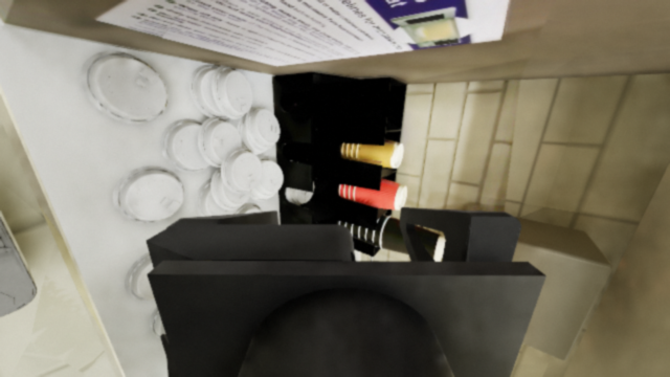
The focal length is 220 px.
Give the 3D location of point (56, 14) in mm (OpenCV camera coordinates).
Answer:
(-221, -138, 178)

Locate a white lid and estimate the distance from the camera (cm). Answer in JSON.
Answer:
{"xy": [127, 95], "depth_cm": 27.4}

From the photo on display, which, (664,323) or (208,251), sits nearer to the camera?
(208,251)

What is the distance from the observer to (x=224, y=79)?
1.150ft

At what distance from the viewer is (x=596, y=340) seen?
1.521 feet

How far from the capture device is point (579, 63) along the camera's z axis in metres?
0.30

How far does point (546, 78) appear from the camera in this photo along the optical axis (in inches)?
16.79

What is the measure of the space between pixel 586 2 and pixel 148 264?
522mm

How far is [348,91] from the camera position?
0.49m

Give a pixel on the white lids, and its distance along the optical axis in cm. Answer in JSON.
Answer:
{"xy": [231, 91], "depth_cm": 36.5}

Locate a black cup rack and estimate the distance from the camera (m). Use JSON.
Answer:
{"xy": [307, 97], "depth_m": 0.552}

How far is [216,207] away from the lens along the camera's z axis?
39.7cm

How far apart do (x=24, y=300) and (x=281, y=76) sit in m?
0.99

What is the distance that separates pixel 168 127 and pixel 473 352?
41.1 centimetres

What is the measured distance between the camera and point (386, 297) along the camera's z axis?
58 millimetres

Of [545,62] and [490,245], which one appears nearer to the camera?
[490,245]

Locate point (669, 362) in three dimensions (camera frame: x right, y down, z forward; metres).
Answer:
(0.460, 0.239, 0.309)

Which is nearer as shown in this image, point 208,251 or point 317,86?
point 208,251

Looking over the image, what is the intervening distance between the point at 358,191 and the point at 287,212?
17.9 centimetres

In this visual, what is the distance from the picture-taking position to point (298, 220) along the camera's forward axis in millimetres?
524
